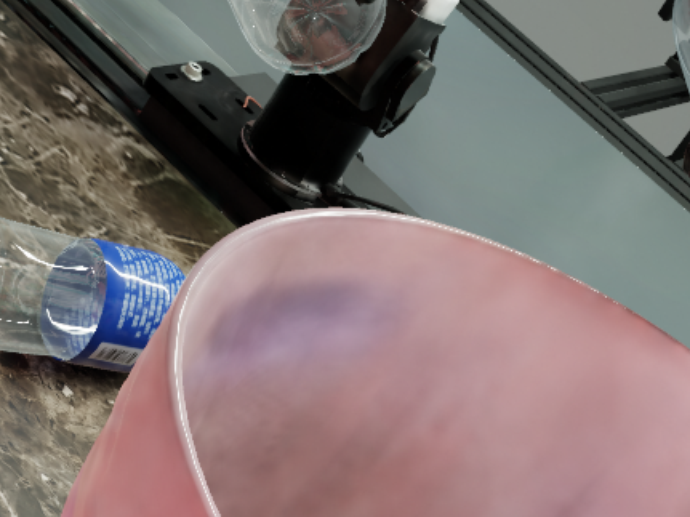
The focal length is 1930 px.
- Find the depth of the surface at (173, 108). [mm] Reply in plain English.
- 1179 mm from the camera.
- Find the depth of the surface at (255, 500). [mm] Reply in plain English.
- 609 mm from the camera.
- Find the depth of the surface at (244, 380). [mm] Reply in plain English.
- 564 mm from the camera.
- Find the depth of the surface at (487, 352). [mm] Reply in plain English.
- 607 mm from the camera.
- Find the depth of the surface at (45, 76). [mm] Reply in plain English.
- 1174 mm from the camera.
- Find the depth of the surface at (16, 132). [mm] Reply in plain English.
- 1106 mm from the camera.
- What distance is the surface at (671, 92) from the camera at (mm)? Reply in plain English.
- Roughly 1821 mm.
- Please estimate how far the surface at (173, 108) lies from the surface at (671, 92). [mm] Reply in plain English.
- Roughly 768 mm in a straight line.
